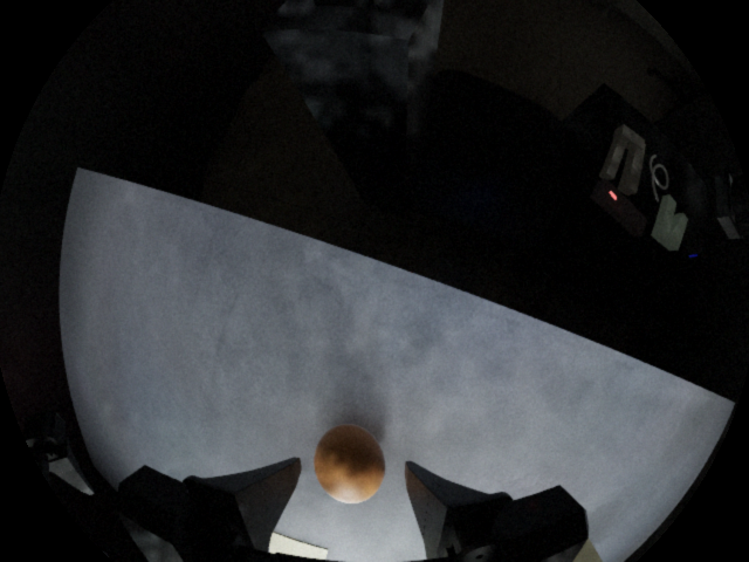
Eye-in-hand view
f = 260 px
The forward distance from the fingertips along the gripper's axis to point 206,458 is 4 centimeters.
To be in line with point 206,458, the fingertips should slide 14 centimeters to the left.
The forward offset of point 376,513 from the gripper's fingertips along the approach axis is 3 centimeters.
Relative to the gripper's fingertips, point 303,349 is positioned 3 centimeters to the left, 7 centimeters up and 2 centimeters forward.
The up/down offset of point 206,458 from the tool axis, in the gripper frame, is 5 centimeters down.
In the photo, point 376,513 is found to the right of the gripper.
